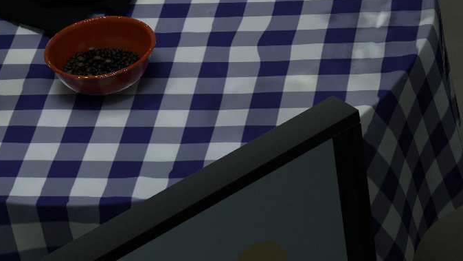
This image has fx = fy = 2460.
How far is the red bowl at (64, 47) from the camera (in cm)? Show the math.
Physical size ≈ 15.9 cm
Opposite edges: (43, 55), (150, 55)
Apparent size = 150 - 43 = 107 px
Distance = focal length × physical size / apparent size = 2460 × 15.9 / 107 = 365.6 cm
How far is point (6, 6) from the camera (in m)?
3.788
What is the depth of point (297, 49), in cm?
358.7
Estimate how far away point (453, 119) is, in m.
3.629
